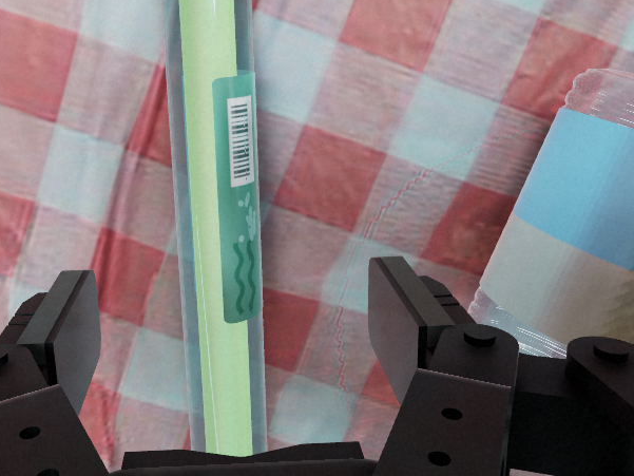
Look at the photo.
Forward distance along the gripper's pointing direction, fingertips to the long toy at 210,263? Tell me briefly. 6.0 cm.
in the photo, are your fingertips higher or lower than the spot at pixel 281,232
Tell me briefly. In the photo, the fingertips appear lower than the spot at pixel 281,232.
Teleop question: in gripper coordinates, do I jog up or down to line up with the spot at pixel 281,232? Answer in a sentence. It's down in the gripper's frame.
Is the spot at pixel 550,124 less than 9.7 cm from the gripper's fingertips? No
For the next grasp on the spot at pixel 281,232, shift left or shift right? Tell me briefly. right
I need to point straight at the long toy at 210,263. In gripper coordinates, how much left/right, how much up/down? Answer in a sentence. It's 0.6 cm left and 1.4 cm down.
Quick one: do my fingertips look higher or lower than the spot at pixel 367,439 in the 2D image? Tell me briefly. The fingertips are higher in the 2D image.
